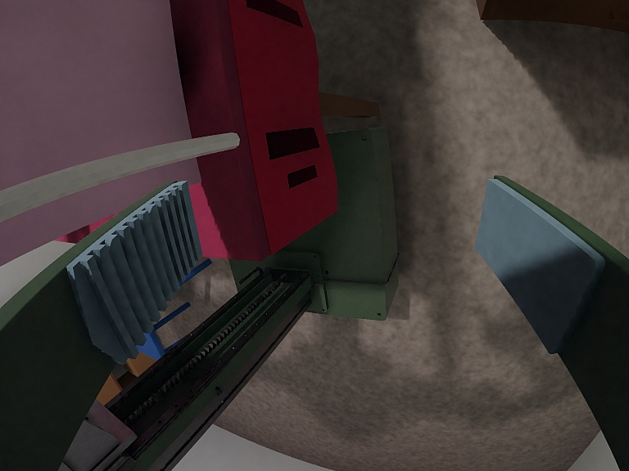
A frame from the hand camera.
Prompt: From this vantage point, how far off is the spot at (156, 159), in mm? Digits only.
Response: 143

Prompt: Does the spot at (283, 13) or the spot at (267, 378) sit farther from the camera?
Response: spot at (267, 378)

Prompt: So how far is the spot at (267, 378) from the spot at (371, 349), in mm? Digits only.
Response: 725

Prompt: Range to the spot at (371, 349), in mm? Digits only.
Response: 1180

